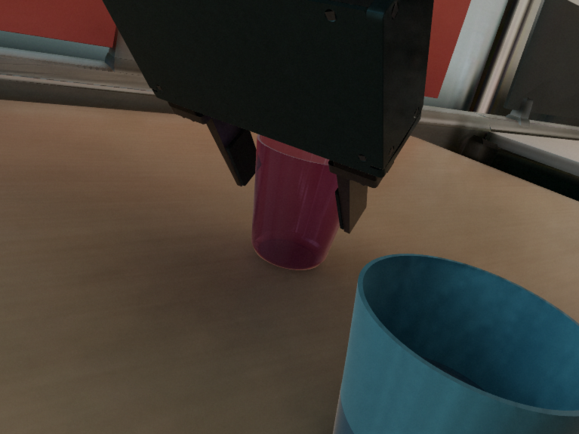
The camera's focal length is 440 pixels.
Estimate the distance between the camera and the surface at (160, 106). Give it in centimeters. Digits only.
69.7
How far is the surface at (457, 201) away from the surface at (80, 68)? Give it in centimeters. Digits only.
55.0
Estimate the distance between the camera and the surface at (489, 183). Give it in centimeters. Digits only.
69.8
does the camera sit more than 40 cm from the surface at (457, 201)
Yes.
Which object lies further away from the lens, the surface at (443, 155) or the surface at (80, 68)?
surface at (443, 155)
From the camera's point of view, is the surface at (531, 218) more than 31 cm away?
Yes.
